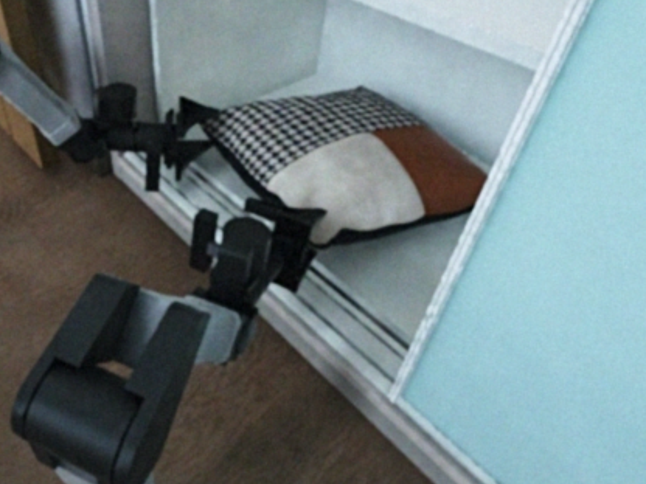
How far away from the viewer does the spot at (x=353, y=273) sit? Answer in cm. 87.0 centimeters
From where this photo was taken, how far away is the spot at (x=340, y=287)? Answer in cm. 86.4 centimeters
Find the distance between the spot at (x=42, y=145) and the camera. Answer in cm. 97.0 centimeters
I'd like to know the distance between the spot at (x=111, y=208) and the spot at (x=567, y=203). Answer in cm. 82.1 centimeters
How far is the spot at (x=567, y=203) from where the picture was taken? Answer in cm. 44.8 centimeters
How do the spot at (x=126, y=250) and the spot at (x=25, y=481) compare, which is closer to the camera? the spot at (x=25, y=481)
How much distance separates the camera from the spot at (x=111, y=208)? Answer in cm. 98.4 centimeters
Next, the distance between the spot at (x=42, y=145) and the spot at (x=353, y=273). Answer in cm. 68.0 centimeters
